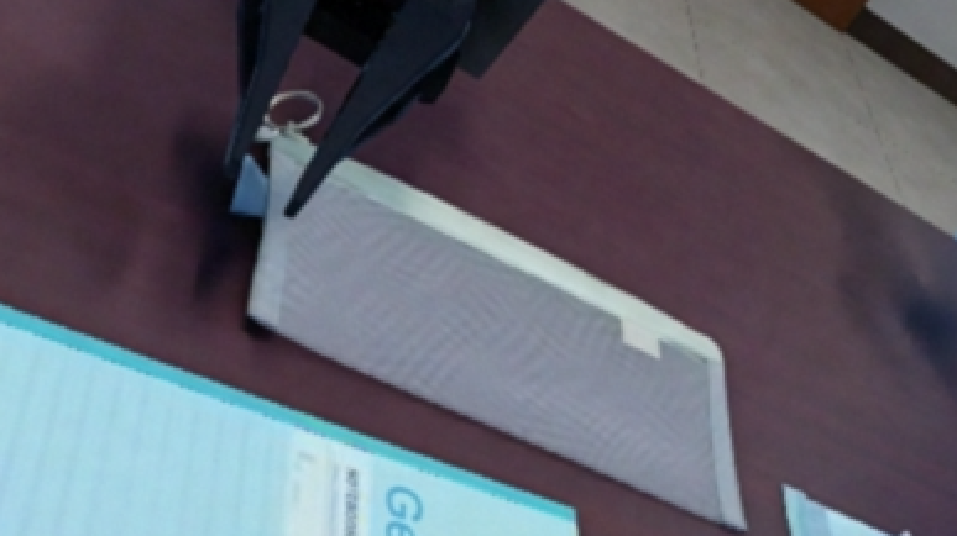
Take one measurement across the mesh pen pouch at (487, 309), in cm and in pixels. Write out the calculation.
Actual size ≈ 22.8 cm
Edges: (237, 184), (729, 430)
Apparent size = √((729 − 237)² + (430 − 184)²) = 550 px
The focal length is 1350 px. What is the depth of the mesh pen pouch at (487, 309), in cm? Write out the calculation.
Depth = focal length × actual size ÷ apparent size = 1350 × 22.8 ÷ 550 = 56.0 cm
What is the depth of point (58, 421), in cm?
38.7
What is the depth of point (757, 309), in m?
0.706
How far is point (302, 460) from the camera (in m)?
0.434
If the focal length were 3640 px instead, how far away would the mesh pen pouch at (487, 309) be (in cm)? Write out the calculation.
Depth = focal length × actual size ÷ apparent size = 3640 × 22.8 ÷ 550 = 150.9 cm
